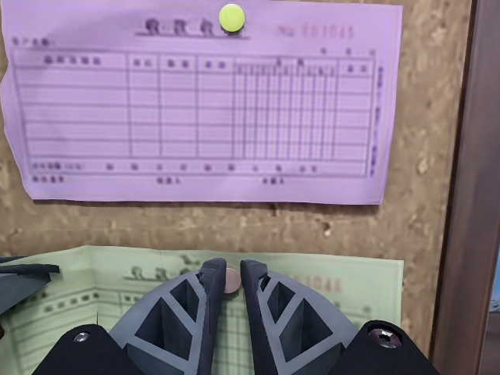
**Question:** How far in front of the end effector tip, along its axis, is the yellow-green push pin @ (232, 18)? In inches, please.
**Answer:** Around 1.1 inches to go.

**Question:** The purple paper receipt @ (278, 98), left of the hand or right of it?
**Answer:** Right, judging by the image.

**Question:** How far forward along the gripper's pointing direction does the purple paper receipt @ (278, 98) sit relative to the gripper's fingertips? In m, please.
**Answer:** 0.027 metres from the fingertips.

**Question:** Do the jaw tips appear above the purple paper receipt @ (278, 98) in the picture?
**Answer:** No.

